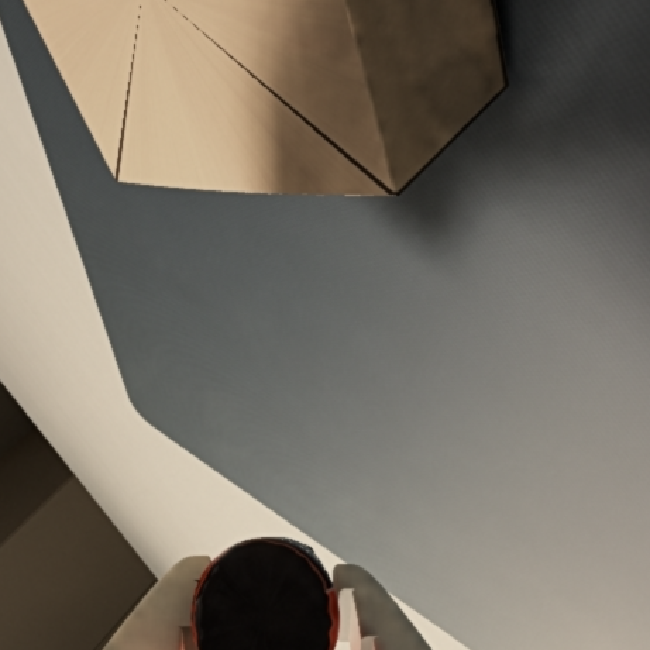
estimated 3D distance, the spot at pixel (302,649) to the red cylindrical battery seen at (291,609) ... 0.005 m.
depth of the red cylindrical battery seen at (291,609) ... 0.090 m.
point-to-point distance the spot at pixel (453,587)–the spot at pixel (578,416) ... 0.108 m.
distance the spot at pixel (387,305) to the spot at pixel (3,207) ... 0.181 m.
